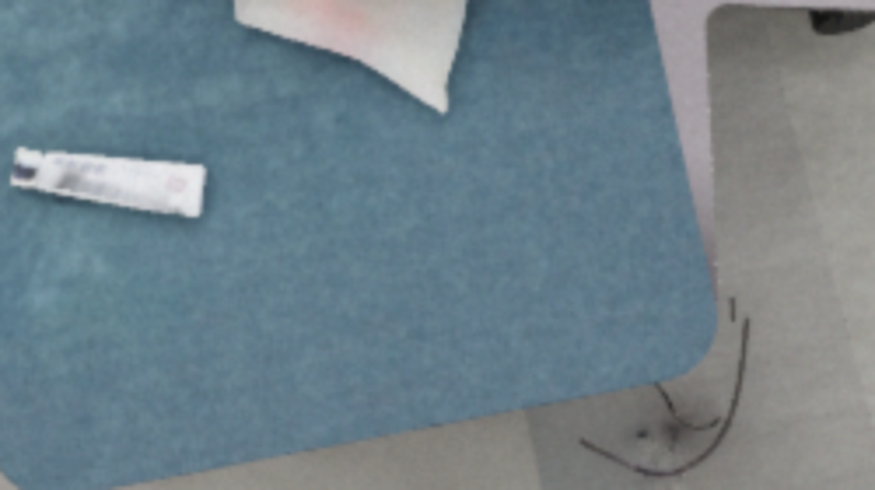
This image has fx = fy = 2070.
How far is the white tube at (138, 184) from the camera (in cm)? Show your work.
Actual span ≈ 15.8 cm
Edge pixels: (35, 174), (202, 191)
Apparent span = √((202 − 35)² + (191 − 174)²) = 168 px
Distance = focal length × actual span ÷ apparent span = 2070 × 15.8 ÷ 168 = 194.7 cm
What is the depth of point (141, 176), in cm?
197.5
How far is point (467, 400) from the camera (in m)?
1.953
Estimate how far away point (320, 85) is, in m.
2.049
